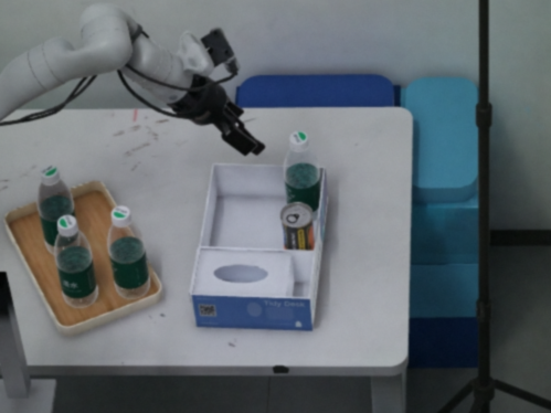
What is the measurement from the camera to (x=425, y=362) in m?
4.50

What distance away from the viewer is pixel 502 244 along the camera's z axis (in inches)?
185.30

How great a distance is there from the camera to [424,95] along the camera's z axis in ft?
14.17

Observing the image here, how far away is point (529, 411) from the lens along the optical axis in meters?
4.42

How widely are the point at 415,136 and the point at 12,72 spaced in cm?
89.8

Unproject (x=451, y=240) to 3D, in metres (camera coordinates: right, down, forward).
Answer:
(0.314, 0.060, 4.241)

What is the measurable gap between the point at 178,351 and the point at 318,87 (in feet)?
2.27

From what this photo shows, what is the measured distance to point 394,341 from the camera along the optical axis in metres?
3.88

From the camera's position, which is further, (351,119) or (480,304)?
(351,119)

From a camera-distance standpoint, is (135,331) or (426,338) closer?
(135,331)

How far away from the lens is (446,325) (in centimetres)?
441.3

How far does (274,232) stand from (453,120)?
43.6 centimetres

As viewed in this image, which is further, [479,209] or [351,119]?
[351,119]

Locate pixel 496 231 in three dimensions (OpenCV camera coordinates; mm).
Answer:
(436, 49, 4679)

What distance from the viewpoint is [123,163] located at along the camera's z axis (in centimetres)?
419.2

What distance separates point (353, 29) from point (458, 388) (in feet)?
2.35

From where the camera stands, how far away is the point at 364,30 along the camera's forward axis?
4.31 m
